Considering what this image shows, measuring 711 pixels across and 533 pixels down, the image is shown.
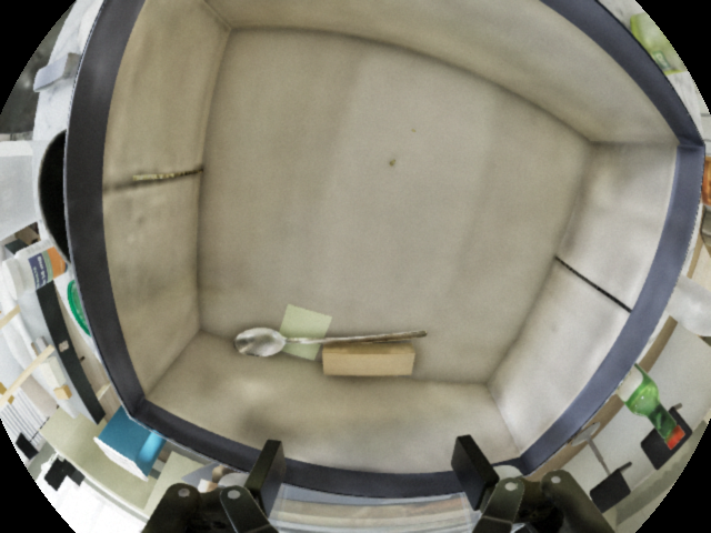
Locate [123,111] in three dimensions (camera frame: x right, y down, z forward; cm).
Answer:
(-11.2, -7.5, 7.8)

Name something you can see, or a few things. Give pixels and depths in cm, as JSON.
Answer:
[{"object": "teaspoon", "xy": [260, 348], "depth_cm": 21.7}, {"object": "wooden block", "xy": [378, 363], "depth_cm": 20.9}, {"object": "green bottle", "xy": [628, 389], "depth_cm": 17.6}]

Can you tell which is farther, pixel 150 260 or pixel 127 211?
pixel 150 260

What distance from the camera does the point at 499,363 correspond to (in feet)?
0.755

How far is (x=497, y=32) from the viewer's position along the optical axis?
86 millimetres

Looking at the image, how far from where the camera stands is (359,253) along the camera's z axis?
0.624ft

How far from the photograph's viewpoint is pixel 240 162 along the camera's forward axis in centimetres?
16.6

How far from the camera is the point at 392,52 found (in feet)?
0.450

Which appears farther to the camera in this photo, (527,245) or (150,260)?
(527,245)

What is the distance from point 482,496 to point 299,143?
0.217m

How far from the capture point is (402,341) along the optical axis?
218mm

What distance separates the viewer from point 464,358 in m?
0.226

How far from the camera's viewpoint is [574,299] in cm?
15.8

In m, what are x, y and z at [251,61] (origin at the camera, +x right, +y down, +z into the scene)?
(-0.073, -0.144, 0.138)

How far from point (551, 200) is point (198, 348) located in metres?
0.323

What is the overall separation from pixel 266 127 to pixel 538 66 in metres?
0.179

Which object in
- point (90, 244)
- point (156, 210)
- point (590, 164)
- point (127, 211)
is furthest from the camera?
point (590, 164)

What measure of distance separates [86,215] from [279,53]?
155 mm
